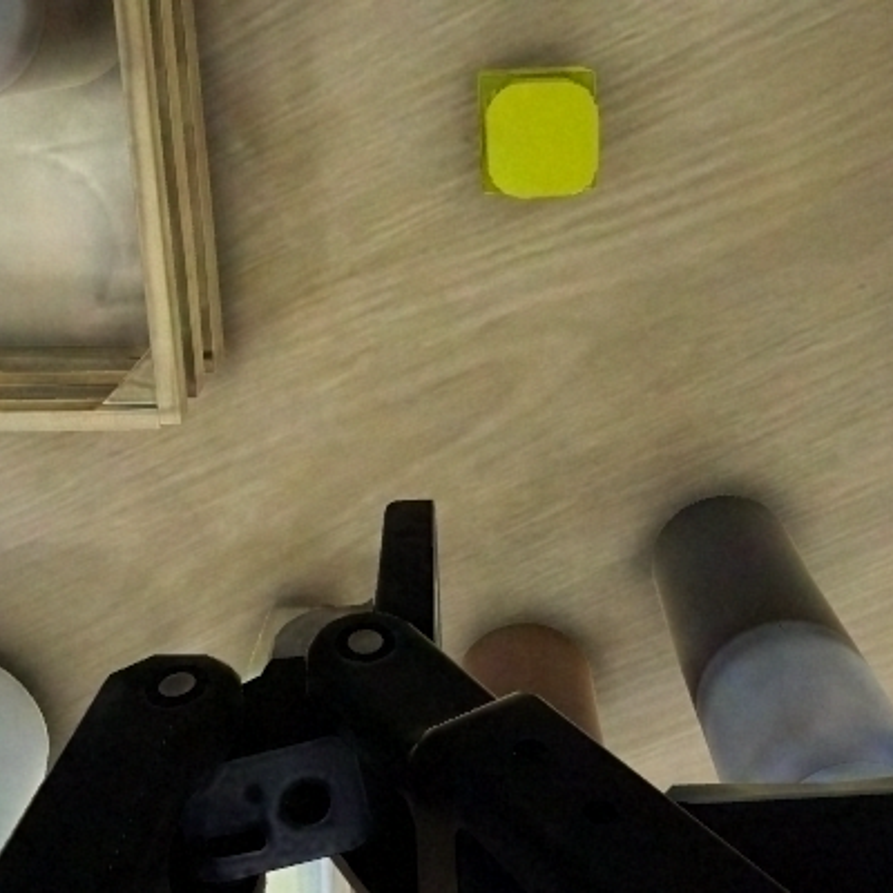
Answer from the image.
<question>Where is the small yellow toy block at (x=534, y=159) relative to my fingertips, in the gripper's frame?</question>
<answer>1.1 centimetres to the left, 3.9 centimetres up and 13.6 centimetres forward</answer>
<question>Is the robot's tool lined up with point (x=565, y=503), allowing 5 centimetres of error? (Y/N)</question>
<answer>N</answer>
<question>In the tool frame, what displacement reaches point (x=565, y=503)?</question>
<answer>0.5 centimetres to the right, 8.2 centimetres down and 19.3 centimetres forward</answer>
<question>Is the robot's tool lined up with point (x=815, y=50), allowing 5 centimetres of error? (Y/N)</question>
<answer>N</answer>
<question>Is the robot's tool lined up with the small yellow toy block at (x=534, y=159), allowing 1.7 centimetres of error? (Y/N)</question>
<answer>N</answer>
